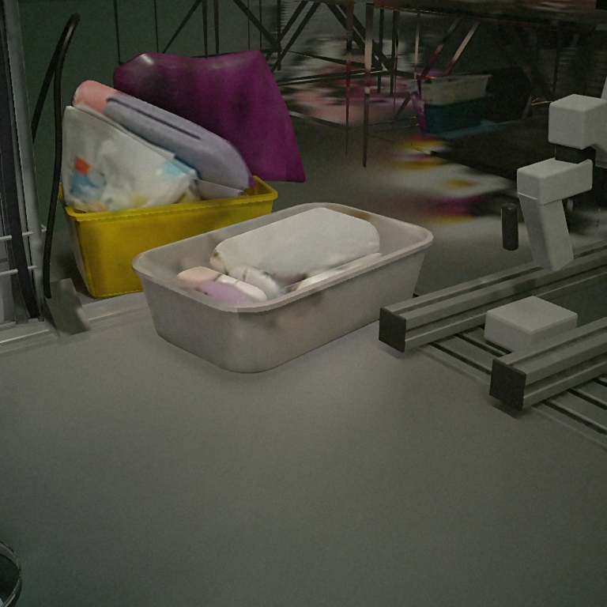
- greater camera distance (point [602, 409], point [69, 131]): point [69, 131]
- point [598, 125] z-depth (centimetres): 68.8
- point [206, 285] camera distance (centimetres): 71.3
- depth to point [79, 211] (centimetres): 88.5
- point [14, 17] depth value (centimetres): 68.2
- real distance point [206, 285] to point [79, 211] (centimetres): 23.8
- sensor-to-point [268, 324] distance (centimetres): 66.7
